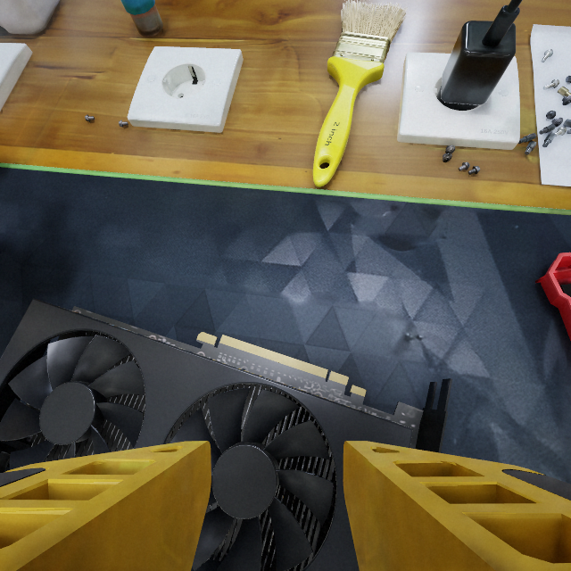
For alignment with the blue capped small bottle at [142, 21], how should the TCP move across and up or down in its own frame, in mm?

Left: 133 mm, up: 272 mm.

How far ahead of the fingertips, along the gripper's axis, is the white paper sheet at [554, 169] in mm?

158 mm.

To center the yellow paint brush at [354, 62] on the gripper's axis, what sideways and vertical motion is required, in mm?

Right: 60 mm, up: 210 mm.

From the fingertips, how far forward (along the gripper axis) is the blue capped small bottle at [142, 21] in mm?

247 mm.

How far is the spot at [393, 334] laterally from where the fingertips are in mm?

Right: 71 mm.

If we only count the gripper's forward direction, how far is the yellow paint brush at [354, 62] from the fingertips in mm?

202 mm.

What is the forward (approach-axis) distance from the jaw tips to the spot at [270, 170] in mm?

183 mm.

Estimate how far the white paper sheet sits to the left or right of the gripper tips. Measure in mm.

Right: 194 mm.

